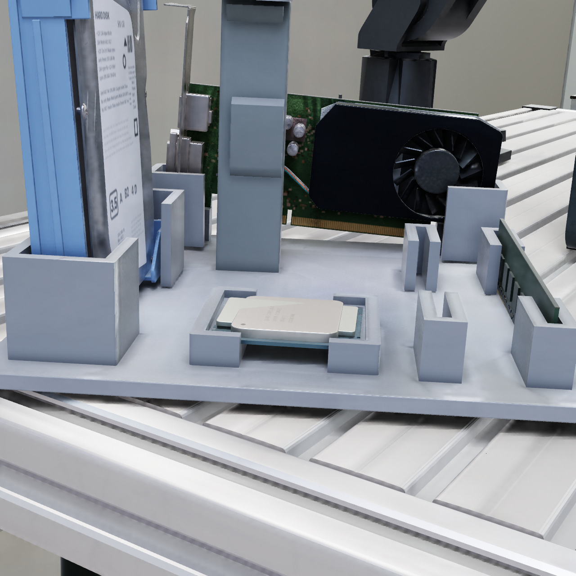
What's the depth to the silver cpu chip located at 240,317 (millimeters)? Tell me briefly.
That's 342 mm.
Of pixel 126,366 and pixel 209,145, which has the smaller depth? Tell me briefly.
Pixel 126,366 is closer to the camera.
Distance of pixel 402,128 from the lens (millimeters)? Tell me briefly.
The camera is 465 mm from pixel 402,128.
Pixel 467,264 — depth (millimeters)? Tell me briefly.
Around 475 mm.
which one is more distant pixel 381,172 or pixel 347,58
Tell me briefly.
It's pixel 347,58.
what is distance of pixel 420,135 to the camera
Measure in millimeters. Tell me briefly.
473 mm from the camera.
